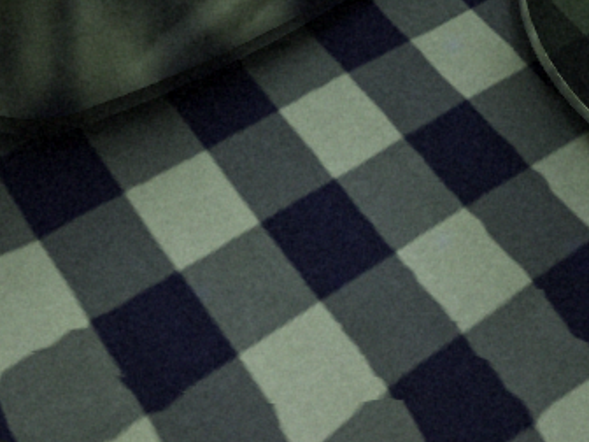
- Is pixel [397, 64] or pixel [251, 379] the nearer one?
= pixel [251, 379]
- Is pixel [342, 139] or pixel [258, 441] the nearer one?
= pixel [258, 441]
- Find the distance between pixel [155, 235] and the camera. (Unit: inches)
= 16.0
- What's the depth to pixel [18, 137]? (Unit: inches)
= 16.6
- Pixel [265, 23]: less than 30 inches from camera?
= Yes
